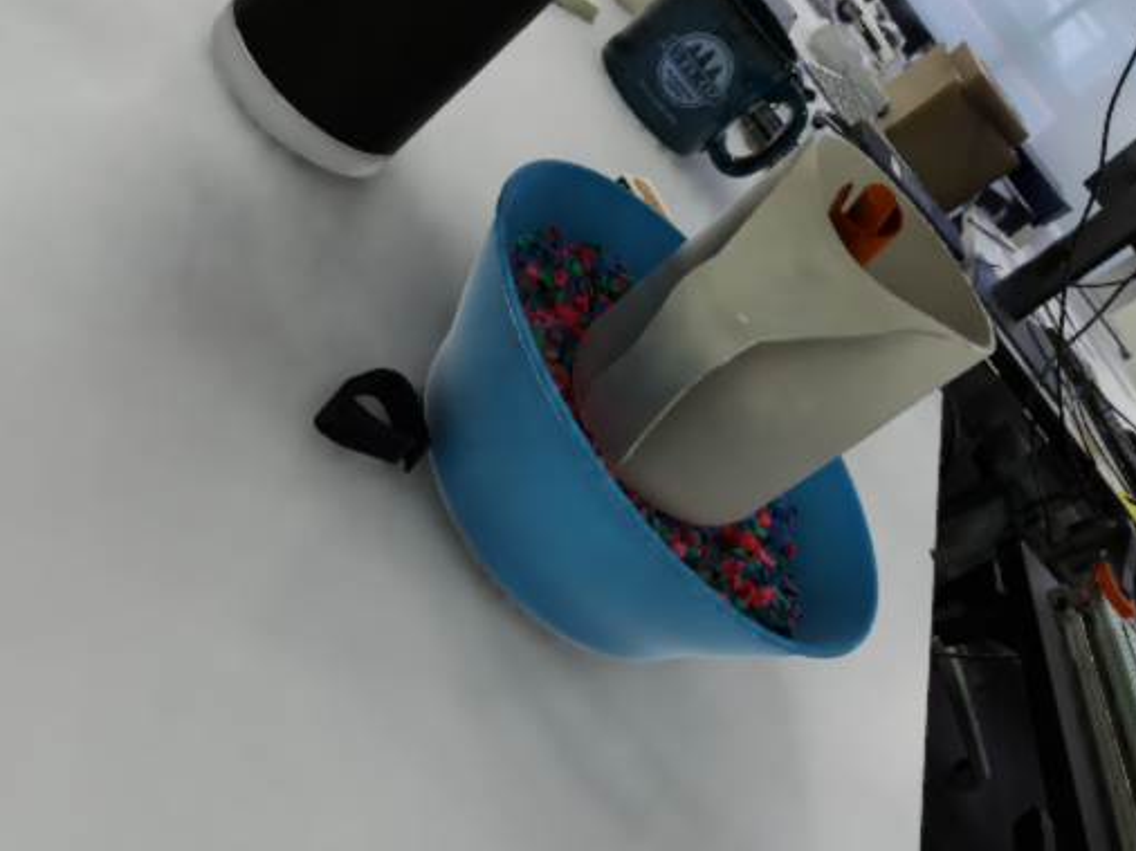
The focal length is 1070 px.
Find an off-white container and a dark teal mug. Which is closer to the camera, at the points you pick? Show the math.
Off-white container: pixel (798, 371), depth ≈ 28.3 cm
Dark teal mug: pixel (683, 32), depth ≈ 65.3 cm
Compare the depths: 28.3 < 65.3
Closer to the camera: off-white container
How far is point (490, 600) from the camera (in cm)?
30.4
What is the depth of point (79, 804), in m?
0.188
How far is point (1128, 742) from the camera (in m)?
0.659
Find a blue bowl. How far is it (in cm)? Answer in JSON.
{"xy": [483, 452], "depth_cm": 28.5}
